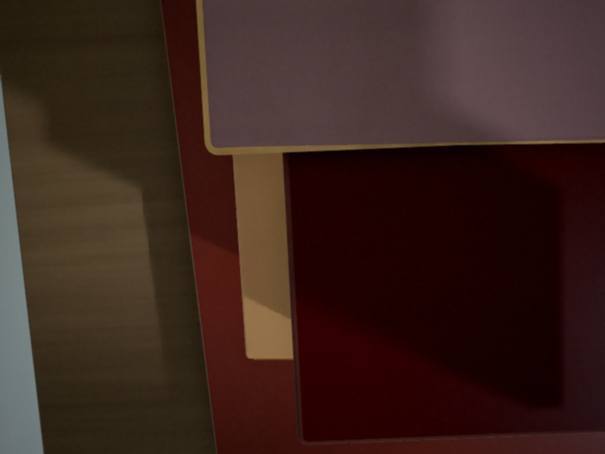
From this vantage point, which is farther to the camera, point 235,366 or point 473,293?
point 235,366

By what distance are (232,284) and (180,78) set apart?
0.078 metres

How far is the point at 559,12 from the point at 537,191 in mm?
25

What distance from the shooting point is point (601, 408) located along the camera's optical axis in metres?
0.088

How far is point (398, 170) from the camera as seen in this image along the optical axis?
0.275ft

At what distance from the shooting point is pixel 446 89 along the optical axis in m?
0.069

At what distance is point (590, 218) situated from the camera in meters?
0.085

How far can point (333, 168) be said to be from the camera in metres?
0.084

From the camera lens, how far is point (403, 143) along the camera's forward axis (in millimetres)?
70

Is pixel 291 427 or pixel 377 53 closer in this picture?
pixel 377 53

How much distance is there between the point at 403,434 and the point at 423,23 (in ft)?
0.182

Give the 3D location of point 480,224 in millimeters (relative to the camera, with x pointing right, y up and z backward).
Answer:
(24, 0, -85)

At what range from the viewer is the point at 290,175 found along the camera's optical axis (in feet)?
0.275

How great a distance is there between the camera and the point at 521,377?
3.45 inches

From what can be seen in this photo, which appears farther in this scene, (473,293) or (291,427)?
(291,427)

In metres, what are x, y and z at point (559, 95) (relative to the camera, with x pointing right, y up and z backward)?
(0.028, 0.014, -0.069)

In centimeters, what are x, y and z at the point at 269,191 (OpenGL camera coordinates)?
(-0.7, 0.8, -14.1)

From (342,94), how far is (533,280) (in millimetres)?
38

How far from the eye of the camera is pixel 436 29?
0.068 m
